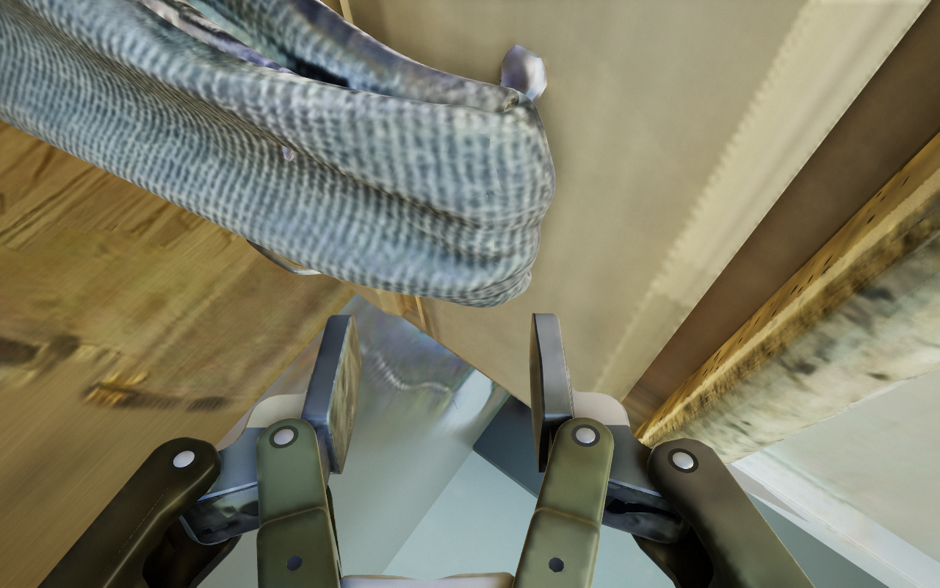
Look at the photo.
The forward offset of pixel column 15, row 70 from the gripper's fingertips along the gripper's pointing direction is 4.9 inches.
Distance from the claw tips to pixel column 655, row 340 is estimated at 4.2 inches.
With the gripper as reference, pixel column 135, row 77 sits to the left.
